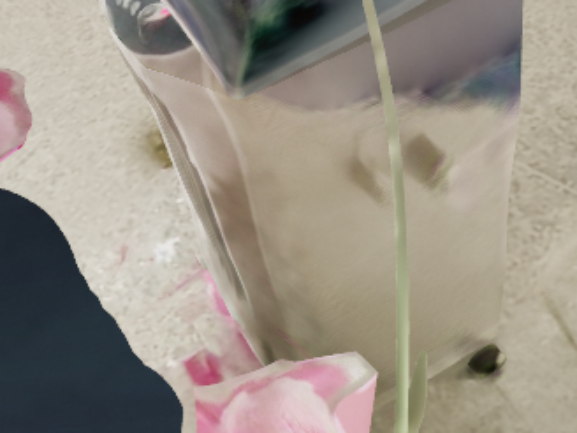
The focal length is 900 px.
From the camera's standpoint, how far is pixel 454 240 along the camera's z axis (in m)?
0.917

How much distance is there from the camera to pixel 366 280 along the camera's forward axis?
2.896 feet

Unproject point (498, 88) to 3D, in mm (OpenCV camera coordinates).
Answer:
(168, -102, 742)

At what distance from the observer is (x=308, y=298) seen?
0.862 meters

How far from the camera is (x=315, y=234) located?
78.3 cm

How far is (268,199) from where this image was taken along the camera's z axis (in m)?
0.754

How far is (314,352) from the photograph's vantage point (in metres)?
0.984

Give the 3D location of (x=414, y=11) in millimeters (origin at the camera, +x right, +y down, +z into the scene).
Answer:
(88, -145, 650)

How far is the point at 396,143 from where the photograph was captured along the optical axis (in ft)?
1.036

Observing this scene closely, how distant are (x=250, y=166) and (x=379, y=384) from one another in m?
0.454

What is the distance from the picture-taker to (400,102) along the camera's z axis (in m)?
0.705
